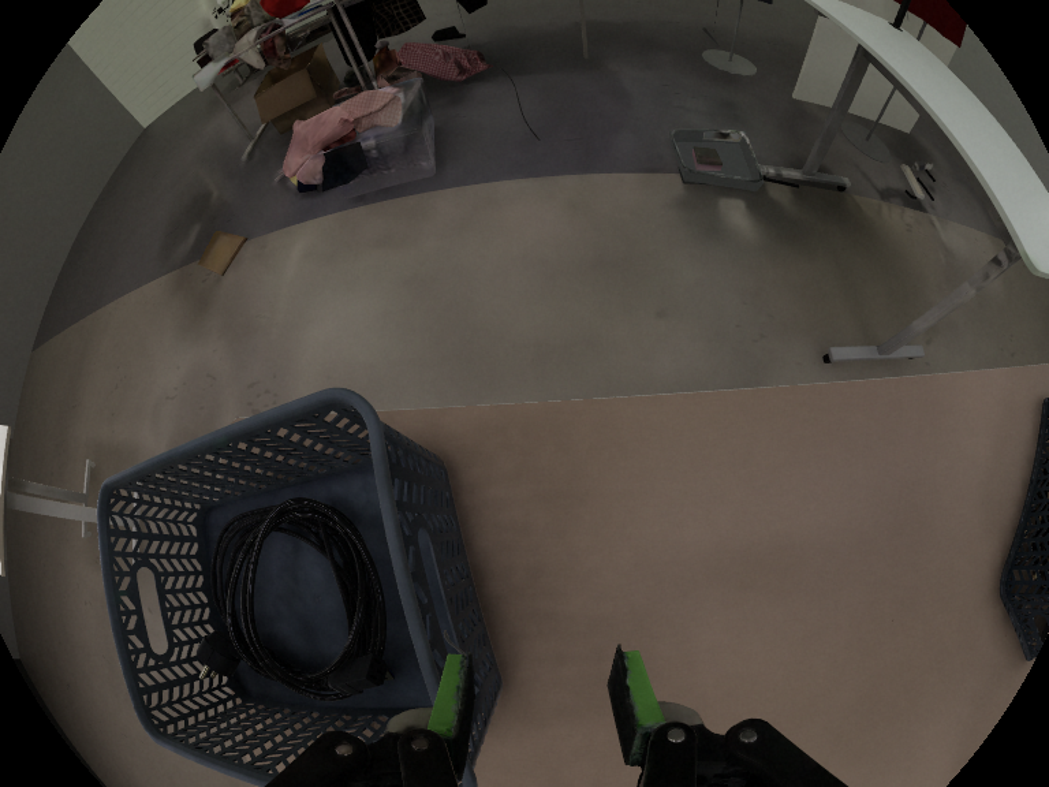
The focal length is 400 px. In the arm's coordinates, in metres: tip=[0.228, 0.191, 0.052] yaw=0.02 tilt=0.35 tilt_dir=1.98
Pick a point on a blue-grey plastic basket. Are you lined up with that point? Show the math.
Blue-grey plastic basket: pixel (400, 537)
Spot straight below the gripper: (562, 591)
Gap right in the picture ≈ -0.061 m
Gap up in the picture ≈ 0.046 m
Picture right, in the arm's axes = (cos(yaw), sin(yaw)) = (cos(0.02), sin(0.02)) = (1.000, 0.020)
Picture up, in the arm's axes = (-sin(yaw), cos(yaw)) = (-0.020, 1.000)
Move = gap right × picture right + gap up × picture up = -0.061 × (1.000, 0.020) + 0.046 × (-0.020, 1.000) = (-0.062, 0.045) m
Target = tip + move = (0.228, 0.191) + (-0.062, 0.045) = (0.166, 0.236) m
Distance to move = √((-0.062)² + 0.045²) = 0.077 m
Lined up (within 0.02 m)? 0.077 ≥ 0.02, so no
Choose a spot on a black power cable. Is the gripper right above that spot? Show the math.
Black power cable: pixel (351, 683)
Spot straight below the gripper: (562, 591)
Gap right in the picture ≈ -0.137 m
Gap up in the picture ≈ -0.070 m
Picture right, in the arm's axes = (cos(yaw), sin(yaw)) = (cos(0.02), sin(0.02)) = (1.000, 0.020)
Picture up, in the arm's axes = (-sin(yaw), cos(yaw)) = (-0.020, 1.000)
Move = gap right × picture right + gap up × picture up = -0.137 × (1.000, 0.020) + (-0.070) × (-0.020, 1.000) = (-0.136, -0.073) m
Target = tip + move = (0.228, 0.191) + (-0.136, -0.073) = (0.092, 0.118) m
Distance to move = √((-0.136)² + (-0.073)²) = 0.154 m
Lined up (within 0.02 m)? 0.154 ≥ 0.02, so no
